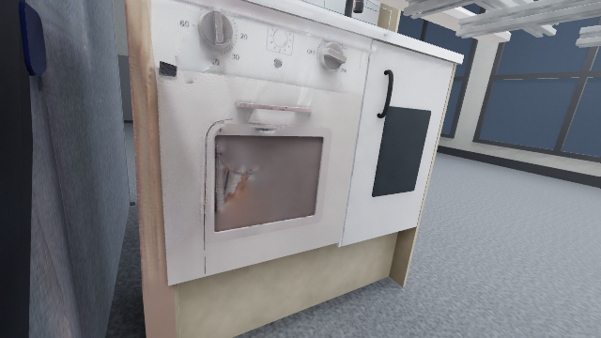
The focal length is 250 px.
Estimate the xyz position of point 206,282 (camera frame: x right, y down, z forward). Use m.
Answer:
(-0.178, 0.213, 0.469)

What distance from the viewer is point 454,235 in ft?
3.60

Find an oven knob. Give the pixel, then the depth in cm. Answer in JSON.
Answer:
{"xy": [329, 53], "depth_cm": 38.5}

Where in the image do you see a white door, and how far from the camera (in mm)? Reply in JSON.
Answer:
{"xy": [414, 116], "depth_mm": 556}

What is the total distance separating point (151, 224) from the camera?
345 millimetres

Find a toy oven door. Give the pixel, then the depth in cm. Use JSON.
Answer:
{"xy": [237, 174], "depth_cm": 38.6}

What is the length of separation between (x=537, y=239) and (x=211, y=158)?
1465 mm

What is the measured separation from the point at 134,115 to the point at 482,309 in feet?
3.00

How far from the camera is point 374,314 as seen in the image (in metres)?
0.63

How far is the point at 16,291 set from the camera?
0.645 feet

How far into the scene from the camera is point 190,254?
1.248 feet

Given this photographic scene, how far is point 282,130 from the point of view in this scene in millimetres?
400

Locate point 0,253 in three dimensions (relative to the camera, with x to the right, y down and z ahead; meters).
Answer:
(-0.217, 0.061, 0.180)

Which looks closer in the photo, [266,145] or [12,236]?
[12,236]

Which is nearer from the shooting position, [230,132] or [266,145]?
[230,132]

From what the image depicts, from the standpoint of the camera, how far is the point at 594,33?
0.31 metres

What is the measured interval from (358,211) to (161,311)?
400 millimetres

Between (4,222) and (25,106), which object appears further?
(25,106)

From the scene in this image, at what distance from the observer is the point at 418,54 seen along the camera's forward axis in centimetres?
51.4

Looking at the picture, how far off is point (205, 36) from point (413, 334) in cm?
72.7
